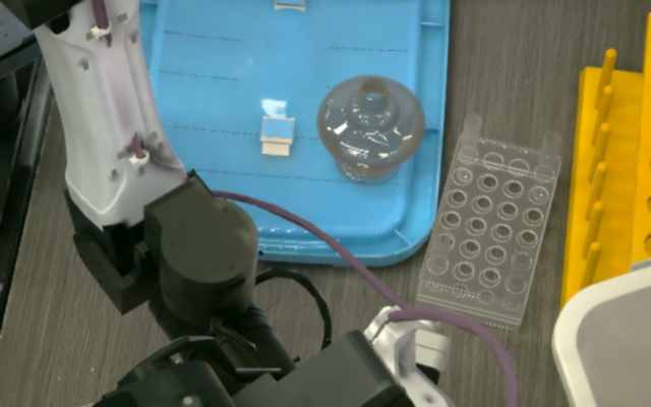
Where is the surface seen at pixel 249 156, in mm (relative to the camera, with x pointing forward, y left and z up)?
(1628, 55, 34)

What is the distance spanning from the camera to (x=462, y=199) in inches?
64.00

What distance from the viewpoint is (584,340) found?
1395 mm

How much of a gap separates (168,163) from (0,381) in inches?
10.44

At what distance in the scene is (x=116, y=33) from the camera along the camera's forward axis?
127.0 centimetres

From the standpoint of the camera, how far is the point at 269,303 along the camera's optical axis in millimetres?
1576

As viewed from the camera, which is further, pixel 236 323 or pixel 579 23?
pixel 579 23

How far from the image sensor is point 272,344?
135.3 centimetres

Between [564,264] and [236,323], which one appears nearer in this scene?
[236,323]

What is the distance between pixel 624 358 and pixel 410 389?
0.281 meters

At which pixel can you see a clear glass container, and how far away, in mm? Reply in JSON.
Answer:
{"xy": [368, 128], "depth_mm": 1562}

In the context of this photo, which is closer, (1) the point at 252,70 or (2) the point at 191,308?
(2) the point at 191,308

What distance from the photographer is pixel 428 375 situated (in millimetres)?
1351

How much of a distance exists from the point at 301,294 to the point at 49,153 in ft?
0.715

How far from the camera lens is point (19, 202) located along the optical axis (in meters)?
1.612

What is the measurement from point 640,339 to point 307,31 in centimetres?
39.5

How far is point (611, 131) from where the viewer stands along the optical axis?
1645 mm

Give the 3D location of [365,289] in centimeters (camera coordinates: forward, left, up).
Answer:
(158.4, -2.8, -6.1)
